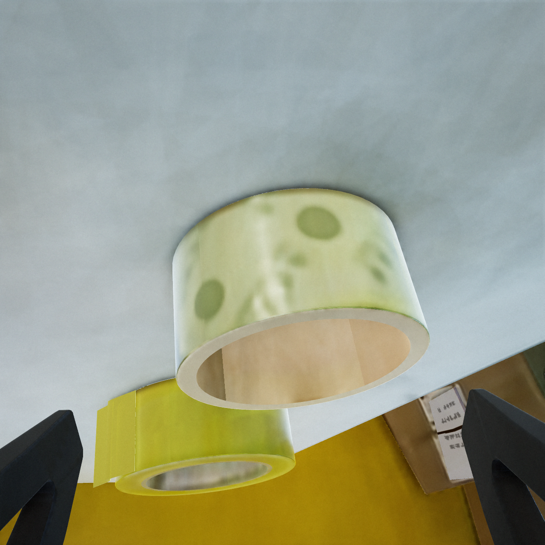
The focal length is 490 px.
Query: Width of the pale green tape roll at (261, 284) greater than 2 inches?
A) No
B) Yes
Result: B) Yes
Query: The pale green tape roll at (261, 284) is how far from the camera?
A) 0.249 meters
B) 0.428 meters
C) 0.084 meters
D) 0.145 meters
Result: D) 0.145 meters
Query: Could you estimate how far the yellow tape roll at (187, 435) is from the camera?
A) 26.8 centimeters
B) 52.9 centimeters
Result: A) 26.8 centimeters
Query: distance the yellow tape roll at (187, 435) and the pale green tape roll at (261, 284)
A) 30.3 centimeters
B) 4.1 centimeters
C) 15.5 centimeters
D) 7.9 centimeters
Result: C) 15.5 centimeters
